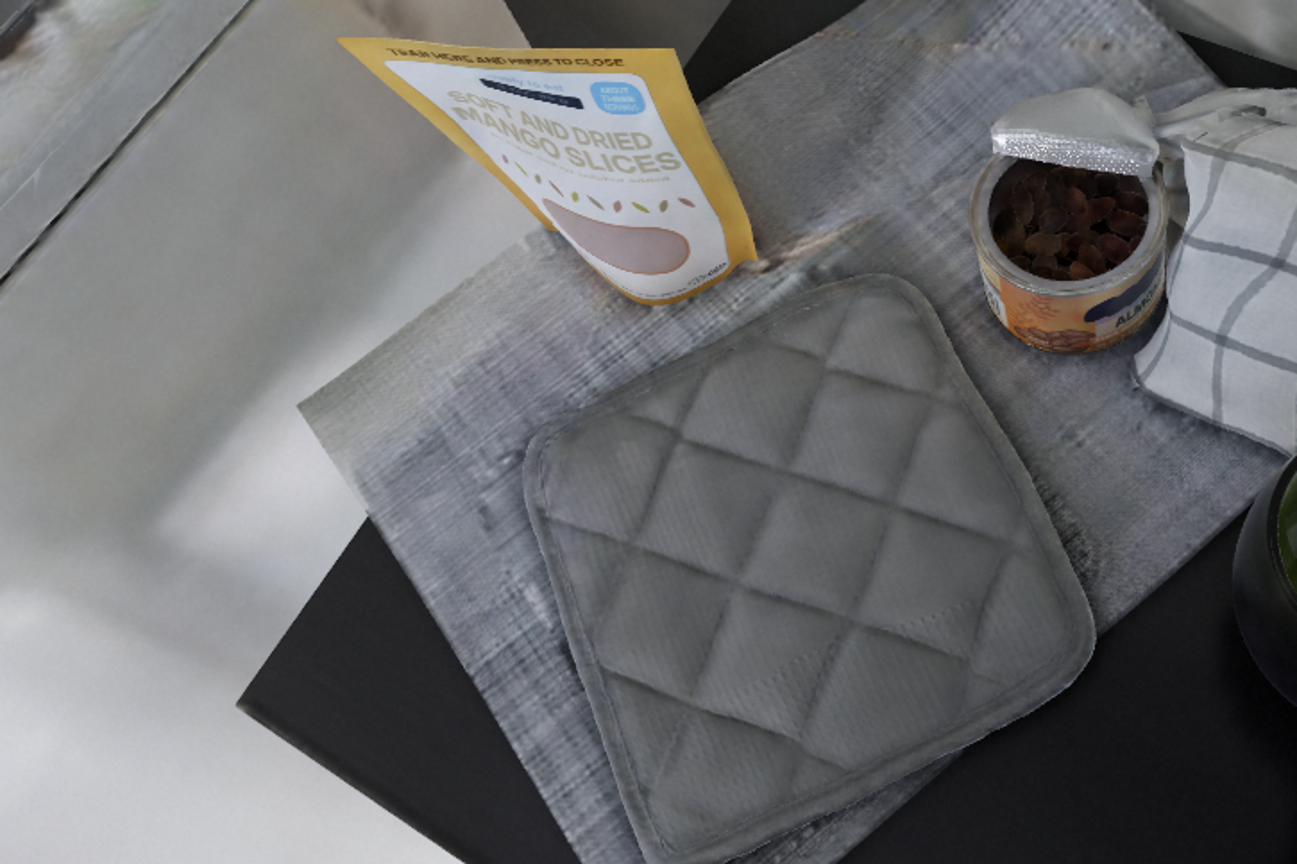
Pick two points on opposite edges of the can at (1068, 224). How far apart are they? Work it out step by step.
Real span ≈ 11.9 cm
Edges: (1068, 88), (1068, 355)
Span in the image = 355 − 88 = 267 px
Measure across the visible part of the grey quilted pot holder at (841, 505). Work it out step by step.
Real span ≈ 20.9 cm
Edges: (594, 717), (1037, 493)
Span in the image = √((1037 − 594)² + (717 − 493)²) = 496 px
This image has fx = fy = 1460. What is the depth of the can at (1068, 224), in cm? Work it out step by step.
Depth = focal length × real span / span in the image = 1460 × 11.9 / 267 = 65.1 cm
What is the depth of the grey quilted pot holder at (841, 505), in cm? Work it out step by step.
Depth = focal length × real span / span in the image = 1460 × 20.9 / 496 = 61.5 cm
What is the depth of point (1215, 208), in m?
0.602
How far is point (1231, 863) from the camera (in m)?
0.553
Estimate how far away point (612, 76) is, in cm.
55.4
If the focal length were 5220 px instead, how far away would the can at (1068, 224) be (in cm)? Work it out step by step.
Depth = focal length × real span / span in the image = 5220 × 11.9 / 267 = 232.7 cm
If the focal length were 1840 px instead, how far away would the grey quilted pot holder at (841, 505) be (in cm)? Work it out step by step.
Depth = focal length × real span / span in the image = 1840 × 20.9 / 496 = 77.5 cm
